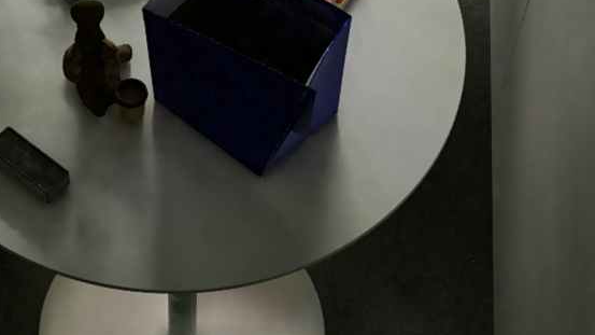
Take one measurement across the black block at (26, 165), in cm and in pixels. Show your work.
Physical size: about 5.5 cm
Edge pixels: (16, 179), (40, 149)
Size in pixels = sqrt((40 - 16)^2 + (179 - 149)^2) = 38 px
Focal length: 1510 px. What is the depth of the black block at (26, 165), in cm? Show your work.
Depth = focal length * physical size / size in pixels = 1510 * 5.5 / 38 = 218.6 cm
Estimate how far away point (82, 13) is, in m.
2.171
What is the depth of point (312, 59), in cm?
224.5
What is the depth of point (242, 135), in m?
2.191
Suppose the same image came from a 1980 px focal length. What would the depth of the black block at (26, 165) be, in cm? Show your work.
Depth = focal length * physical size / size in pixels = 1980 * 5.5 / 38 = 286.6 cm
